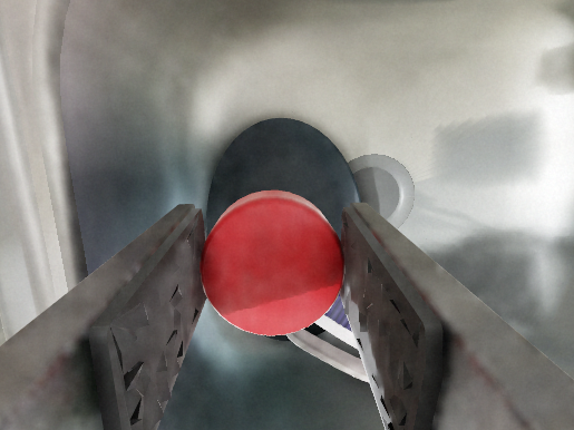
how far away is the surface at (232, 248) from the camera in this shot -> 68 millimeters
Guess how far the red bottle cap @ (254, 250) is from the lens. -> 68 millimeters
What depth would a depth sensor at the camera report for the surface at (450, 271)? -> 331 millimeters
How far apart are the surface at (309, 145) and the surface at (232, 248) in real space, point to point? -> 228 millimeters
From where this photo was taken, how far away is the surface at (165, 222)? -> 62 millimeters
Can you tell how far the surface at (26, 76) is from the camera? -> 118 millimeters
